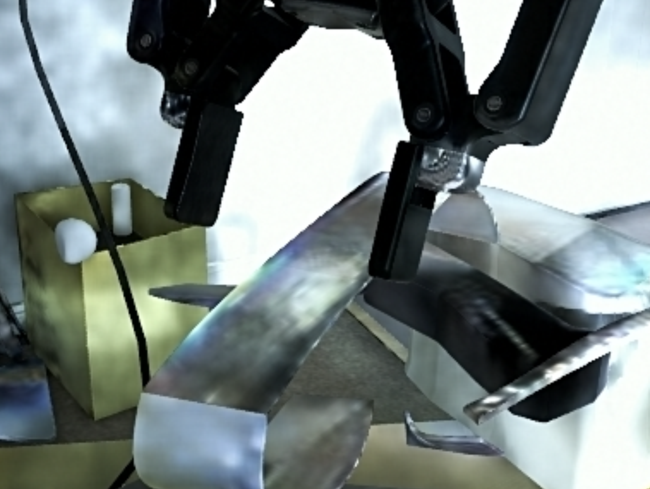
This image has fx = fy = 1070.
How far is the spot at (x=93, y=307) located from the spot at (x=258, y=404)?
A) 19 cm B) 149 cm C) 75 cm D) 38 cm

B) 149 cm

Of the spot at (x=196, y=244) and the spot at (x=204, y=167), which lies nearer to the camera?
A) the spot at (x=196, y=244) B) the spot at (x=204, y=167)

B) the spot at (x=204, y=167)

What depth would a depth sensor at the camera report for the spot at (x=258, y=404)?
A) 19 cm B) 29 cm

B) 29 cm

